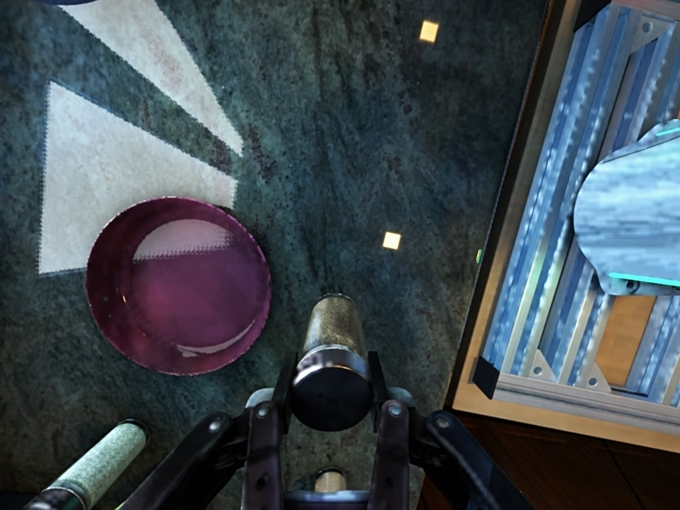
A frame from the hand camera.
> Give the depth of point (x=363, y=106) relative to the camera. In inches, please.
9.9 in from the camera.
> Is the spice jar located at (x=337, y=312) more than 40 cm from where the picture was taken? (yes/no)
No
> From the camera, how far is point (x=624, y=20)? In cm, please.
Its depth is about 26.4 cm.
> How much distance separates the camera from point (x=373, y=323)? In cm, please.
Looks like 27.3 cm.
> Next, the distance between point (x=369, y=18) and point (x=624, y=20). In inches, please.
They're about 11.1 in apart.
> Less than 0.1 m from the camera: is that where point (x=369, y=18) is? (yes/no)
No
